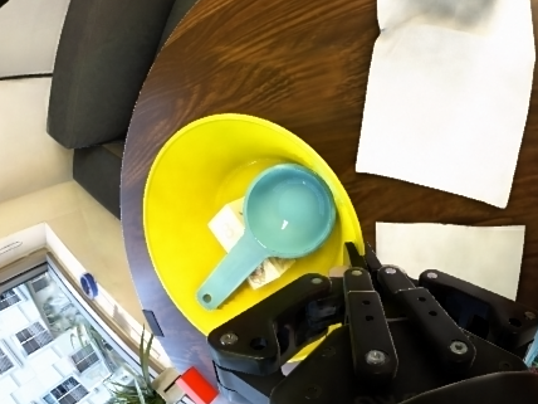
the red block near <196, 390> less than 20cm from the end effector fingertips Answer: no
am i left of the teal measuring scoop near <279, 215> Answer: no
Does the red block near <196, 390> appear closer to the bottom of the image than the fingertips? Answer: Yes.
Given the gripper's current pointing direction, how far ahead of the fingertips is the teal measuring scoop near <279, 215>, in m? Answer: Estimated 0.058m.
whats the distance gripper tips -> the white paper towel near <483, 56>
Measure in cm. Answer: Around 16.8cm to the white paper towel near <483, 56>.
